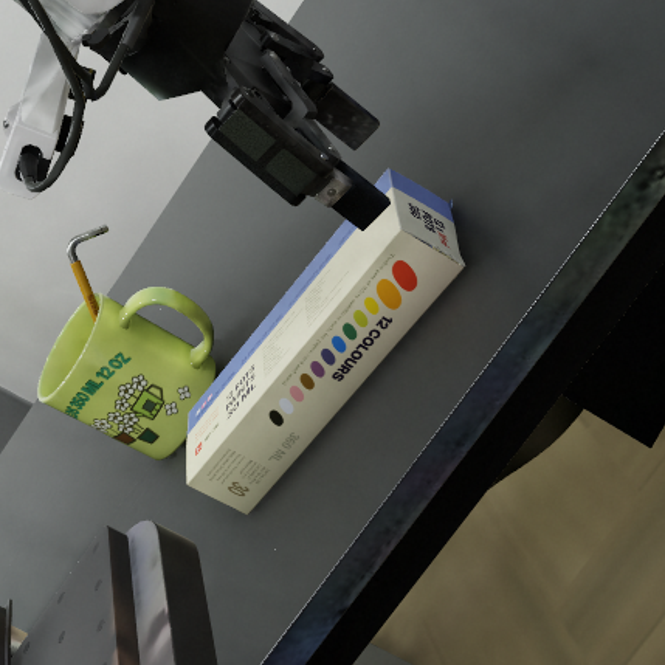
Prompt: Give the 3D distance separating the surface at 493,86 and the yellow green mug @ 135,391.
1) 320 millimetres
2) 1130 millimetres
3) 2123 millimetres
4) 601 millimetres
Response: 1

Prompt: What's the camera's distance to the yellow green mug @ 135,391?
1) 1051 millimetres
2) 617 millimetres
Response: 1

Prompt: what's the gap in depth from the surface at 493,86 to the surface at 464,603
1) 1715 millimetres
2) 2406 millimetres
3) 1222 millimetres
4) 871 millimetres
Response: 3

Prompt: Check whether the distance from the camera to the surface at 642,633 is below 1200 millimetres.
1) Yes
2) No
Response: 2

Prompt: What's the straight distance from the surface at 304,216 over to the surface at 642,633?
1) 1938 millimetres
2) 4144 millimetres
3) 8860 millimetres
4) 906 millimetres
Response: 4

